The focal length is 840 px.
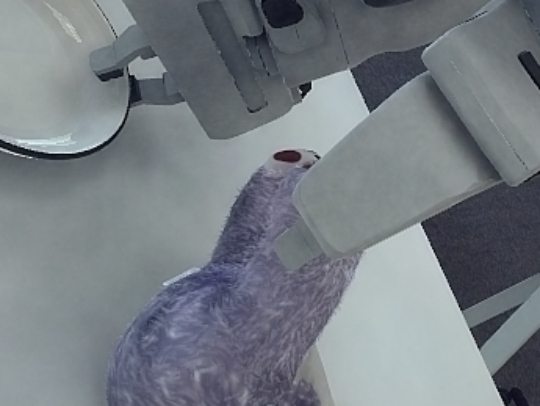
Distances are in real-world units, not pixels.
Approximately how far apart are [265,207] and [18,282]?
0.478 feet

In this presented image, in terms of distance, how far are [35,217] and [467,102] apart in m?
0.313

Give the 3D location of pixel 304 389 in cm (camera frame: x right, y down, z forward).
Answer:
(1.9, 10.2, 47.0)

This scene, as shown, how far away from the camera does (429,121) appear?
317 millimetres

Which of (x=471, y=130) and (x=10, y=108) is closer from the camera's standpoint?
(x=471, y=130)

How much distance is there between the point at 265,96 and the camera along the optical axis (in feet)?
2.094

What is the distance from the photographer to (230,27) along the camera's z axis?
0.559 metres

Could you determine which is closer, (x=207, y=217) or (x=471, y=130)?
(x=471, y=130)

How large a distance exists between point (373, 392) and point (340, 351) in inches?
1.79

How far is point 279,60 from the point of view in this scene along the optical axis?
0.562 metres

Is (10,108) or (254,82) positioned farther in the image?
(254,82)

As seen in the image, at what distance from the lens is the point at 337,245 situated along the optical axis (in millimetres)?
335

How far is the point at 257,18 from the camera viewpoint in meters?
0.539

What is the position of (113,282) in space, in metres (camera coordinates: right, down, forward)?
(-0.098, 0.050, 0.552)

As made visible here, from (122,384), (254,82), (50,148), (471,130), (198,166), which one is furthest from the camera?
(198,166)

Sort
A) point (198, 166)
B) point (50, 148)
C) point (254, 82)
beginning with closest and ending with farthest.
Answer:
1. point (50, 148)
2. point (254, 82)
3. point (198, 166)

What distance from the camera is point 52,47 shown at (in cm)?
59.6

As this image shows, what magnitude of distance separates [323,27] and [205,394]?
246 mm

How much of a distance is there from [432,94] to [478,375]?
59.6 centimetres

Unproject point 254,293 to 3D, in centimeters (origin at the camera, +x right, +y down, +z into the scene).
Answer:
(-0.8, 4.7, 44.9)

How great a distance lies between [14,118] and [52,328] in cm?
13.4

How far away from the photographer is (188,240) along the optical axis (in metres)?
0.625

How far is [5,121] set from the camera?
0.533 metres
